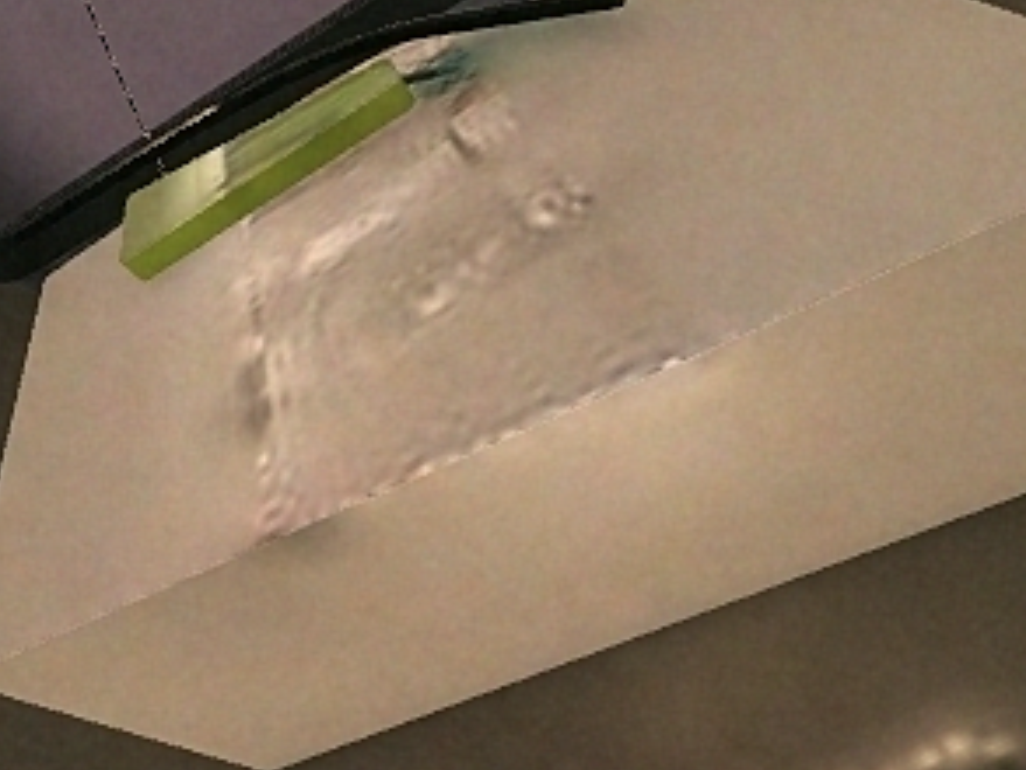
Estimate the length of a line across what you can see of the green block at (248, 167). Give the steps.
Actual size ≈ 14.0 cm
Edge pixels: (119, 250), (398, 72)
Apparent size = √((398 − 119)² + (250 − 72)²) = 331 px
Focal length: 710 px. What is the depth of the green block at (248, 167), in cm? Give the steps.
Distance from the camera = focal length × actual size / apparent size = 710 × 14.0 / 331 = 30.0 cm
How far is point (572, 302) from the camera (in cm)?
19.0
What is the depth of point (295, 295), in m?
0.249
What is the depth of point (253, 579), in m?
0.195
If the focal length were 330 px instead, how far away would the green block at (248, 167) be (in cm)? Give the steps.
Distance from the camera = focal length × actual size / apparent size = 330 × 14.0 / 331 = 14.0 cm
